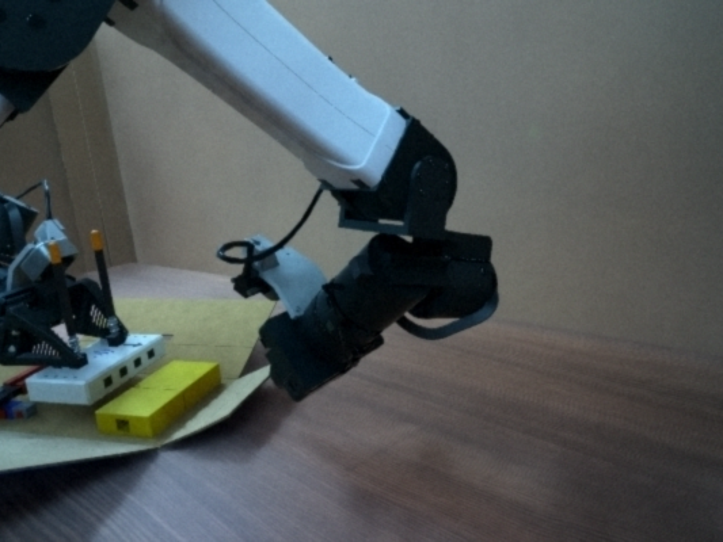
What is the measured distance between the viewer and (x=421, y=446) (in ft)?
1.598

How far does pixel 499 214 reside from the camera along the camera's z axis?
0.762 m

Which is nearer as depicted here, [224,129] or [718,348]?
[718,348]

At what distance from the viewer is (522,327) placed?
75.9cm

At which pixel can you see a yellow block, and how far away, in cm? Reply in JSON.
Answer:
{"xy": [147, 408], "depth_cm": 53.5}

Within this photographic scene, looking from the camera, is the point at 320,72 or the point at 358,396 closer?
the point at 320,72

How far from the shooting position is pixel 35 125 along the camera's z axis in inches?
48.36

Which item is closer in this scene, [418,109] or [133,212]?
[418,109]

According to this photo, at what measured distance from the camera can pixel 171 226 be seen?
50.58 inches

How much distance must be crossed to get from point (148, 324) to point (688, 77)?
701 millimetres

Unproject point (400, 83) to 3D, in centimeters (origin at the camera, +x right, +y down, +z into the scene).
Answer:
(5.6, -27.1, 81.5)

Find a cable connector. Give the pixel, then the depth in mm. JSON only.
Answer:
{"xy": [27, 412], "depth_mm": 582}

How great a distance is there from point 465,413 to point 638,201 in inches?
12.57

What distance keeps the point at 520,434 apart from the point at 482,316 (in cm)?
12.3

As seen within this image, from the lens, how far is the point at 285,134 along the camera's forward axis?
1.129ft

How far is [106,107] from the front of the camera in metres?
1.324

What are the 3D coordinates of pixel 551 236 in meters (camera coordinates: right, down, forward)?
(0.241, -0.044, 0.721)

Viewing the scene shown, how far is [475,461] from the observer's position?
18.09 inches

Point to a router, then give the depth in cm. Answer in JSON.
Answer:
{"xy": [133, 355], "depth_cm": 60.9}

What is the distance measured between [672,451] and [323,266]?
2.151ft
